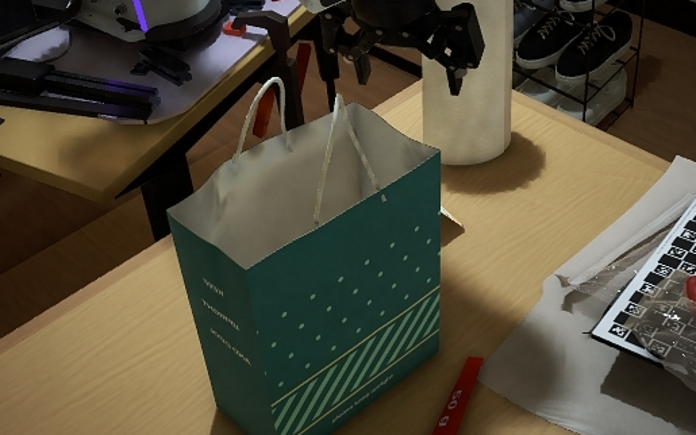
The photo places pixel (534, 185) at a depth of 126.0 centimeters.
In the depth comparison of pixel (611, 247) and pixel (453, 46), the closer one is pixel (453, 46).
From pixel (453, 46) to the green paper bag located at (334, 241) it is 24.3 centimeters.
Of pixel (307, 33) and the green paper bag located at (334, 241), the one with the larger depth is pixel (307, 33).
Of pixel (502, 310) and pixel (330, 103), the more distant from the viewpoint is pixel (330, 103).
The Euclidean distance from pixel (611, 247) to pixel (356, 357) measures 36.6 centimeters.
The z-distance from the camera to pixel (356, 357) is 96.3 centimeters.
